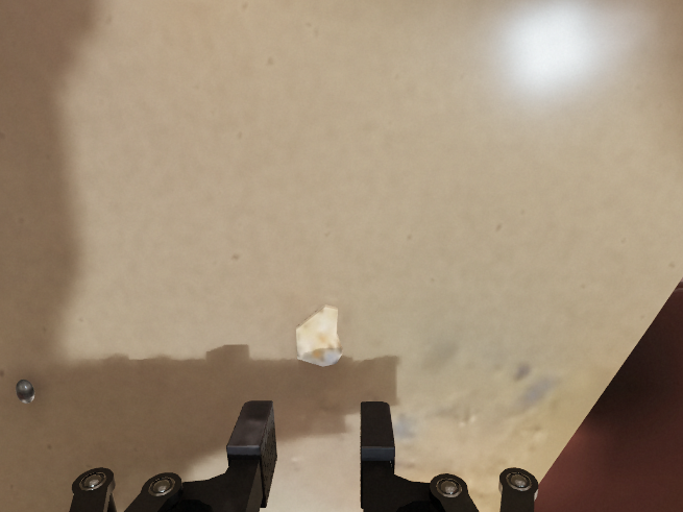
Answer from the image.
Prompt: How far away from the viewer does point [648, 406] sit, in centimeters?
Response: The z-distance from the camera to point [648, 406] is 52.3 centimetres.

Prompt: Looking at this photo, is point [157, 493] or point [682, 490] farther from where the picture was taken?
Response: Measured from the camera, the farther of point [157, 493] and point [682, 490] is point [682, 490].

Prompt: Range to point [580, 439], in centimeters?
Response: The depth of point [580, 439] is 54.0 centimetres.

Prompt: Could you tell me how far apart point [580, 439] and point [682, 490] really are, in centimeters?
Response: A string stretched from point [580, 439] to point [682, 490] would measure 14.5 centimetres.

Prompt: Find the distance between point [680, 382] and the camera. Report lengths in centimeters.
Response: Point [680, 382] sits 51.3 centimetres from the camera.

Prompt: Give the 3D distance separating point [680, 382] and point [585, 464]. Report lengths in centimeters.
Response: Straight-line distance, point [680, 382] to point [585, 464]: 13.6 centimetres.

Prompt: Estimate the real-world distance between point [532, 506] and point [157, 493]. Report lengths in centimeters.
Response: The segment joining point [532, 506] and point [157, 493] has a length of 7.3 centimetres.

Prompt: Depth to point [585, 464], please. Report lengths in centimeters.
Response: The camera sees point [585, 464] at a depth of 55.0 centimetres.

